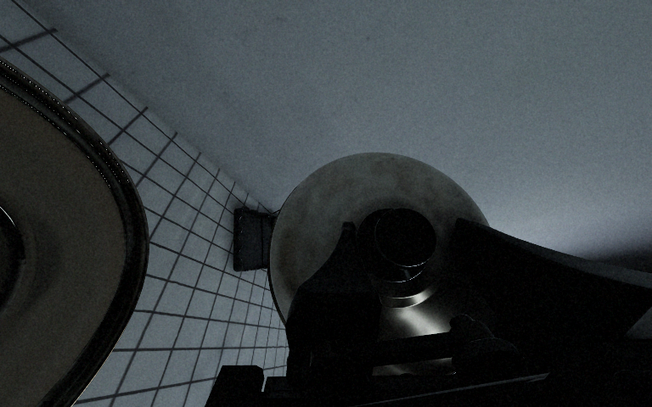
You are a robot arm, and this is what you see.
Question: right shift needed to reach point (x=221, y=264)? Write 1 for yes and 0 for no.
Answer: 0

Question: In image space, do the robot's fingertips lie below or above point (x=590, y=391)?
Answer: above

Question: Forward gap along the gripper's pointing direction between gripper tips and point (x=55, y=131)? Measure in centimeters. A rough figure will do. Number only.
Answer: 3

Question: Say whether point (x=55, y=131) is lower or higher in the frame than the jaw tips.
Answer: higher

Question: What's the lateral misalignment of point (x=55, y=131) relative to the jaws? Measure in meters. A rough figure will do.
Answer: 0.22 to the left

